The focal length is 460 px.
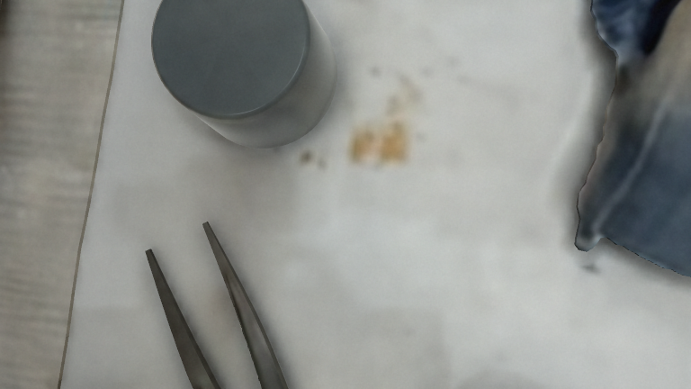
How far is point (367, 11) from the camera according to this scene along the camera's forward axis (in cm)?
18.4

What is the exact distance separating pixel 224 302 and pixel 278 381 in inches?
1.49

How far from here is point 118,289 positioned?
7.48 inches

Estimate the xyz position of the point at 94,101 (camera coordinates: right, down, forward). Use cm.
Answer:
(-10.4, -3.8, 19.0)

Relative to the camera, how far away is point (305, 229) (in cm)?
18.4

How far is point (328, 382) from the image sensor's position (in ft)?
0.598

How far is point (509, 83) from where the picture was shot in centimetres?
17.9

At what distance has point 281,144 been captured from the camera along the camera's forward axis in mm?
182

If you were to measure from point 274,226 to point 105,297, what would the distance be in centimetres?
7.7

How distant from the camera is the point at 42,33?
192mm

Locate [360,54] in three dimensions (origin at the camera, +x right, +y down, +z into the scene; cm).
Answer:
(0.6, -5.6, 18.4)

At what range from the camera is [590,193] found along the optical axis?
172 millimetres

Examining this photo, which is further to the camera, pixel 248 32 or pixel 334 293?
pixel 334 293

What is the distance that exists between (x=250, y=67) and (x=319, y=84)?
0.028 metres

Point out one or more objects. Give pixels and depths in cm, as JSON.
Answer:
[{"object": "dark metal dividers", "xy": [253, 334], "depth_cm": 18.0}, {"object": "small dark cup", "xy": [270, 57], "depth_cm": 14.1}]

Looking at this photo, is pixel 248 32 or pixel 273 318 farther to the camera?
pixel 273 318

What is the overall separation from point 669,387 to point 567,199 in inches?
3.12
